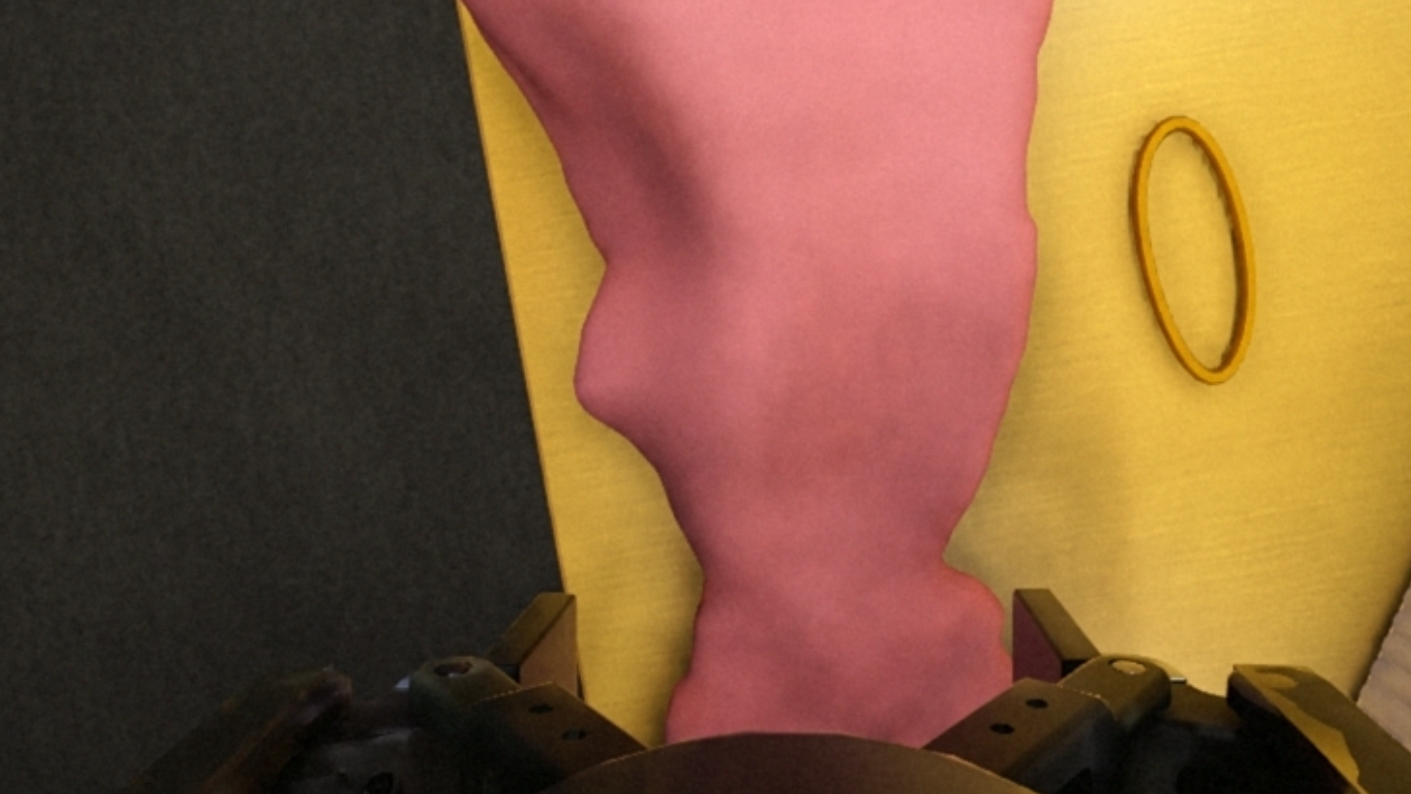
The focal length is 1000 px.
Operator: Determine the length of the golden-brown ring. Report lengths in cm.
Robot: 6.5 centimetres
Operator: how wide the golden-brown ring is (cm)?
Robot: 2.7 centimetres
Operator: What distance is the golden-brown ring from the camera at (cm)?
Robot: 23.8 centimetres
